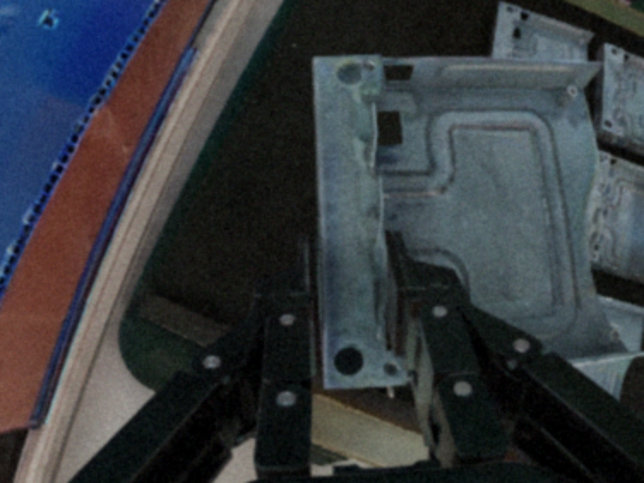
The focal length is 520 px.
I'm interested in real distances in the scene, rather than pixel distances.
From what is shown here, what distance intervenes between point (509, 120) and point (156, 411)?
162 mm

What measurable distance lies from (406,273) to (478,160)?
73mm

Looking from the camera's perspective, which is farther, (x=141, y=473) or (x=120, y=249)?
(x=120, y=249)

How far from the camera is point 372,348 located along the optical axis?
15.0 centimetres

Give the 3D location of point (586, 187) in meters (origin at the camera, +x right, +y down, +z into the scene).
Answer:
(0.102, -0.020, 0.183)

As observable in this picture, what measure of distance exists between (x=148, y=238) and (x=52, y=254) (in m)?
0.32

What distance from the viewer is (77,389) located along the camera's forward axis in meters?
0.27

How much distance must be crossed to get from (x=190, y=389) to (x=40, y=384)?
0.552ft

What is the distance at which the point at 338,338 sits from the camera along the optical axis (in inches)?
5.94

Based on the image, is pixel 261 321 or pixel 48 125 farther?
pixel 48 125

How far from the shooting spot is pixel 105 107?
17.6 centimetres

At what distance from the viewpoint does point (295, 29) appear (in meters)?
0.51

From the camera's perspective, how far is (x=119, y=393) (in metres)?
0.47

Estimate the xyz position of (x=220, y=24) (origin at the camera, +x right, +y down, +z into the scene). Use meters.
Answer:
(-0.061, -0.129, 0.289)

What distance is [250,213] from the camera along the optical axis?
462mm

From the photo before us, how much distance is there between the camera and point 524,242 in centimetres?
17.9

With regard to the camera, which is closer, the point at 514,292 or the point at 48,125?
the point at 514,292

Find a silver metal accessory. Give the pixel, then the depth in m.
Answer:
(636, 100), 0.483 m
